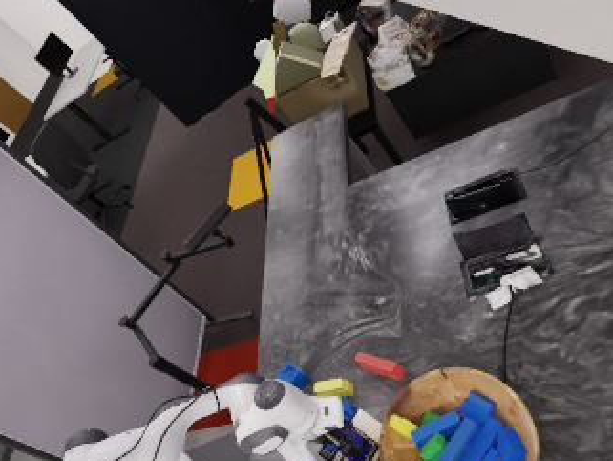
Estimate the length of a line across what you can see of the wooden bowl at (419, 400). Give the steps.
Real span ~ 35.5 cm
Edges: (378, 450), (540, 450)
Span in the image = 540 - 378 = 162 px
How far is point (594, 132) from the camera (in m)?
1.507
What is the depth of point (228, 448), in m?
1.881
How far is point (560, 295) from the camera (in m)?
1.312
